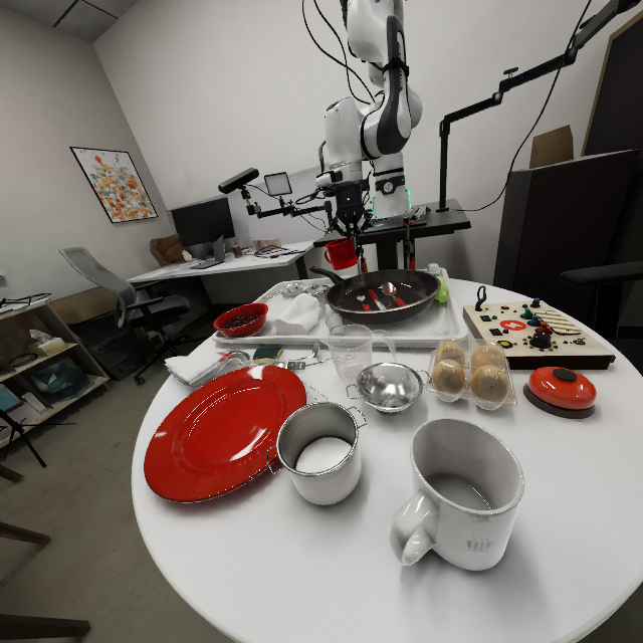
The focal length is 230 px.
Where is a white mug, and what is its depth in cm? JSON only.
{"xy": [455, 479], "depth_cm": 26.0}
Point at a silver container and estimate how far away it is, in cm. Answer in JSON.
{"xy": [330, 437], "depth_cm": 34.2}
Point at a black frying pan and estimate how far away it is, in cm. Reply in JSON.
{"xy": [339, 297], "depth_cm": 75.3}
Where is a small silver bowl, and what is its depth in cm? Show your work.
Position in the image: (392, 379)
Edge pixels: (361, 371), (417, 399)
Size in pixels = √((417 - 361)² + (399 - 371)²) = 63 px
Physical size ≈ 9.9 cm
Depth = focal length × physical size / size in pixels = 230 × 9.9 / 63 = 36.1 cm
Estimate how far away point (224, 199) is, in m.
2.12
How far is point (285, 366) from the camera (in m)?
0.51
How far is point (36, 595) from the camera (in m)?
0.84
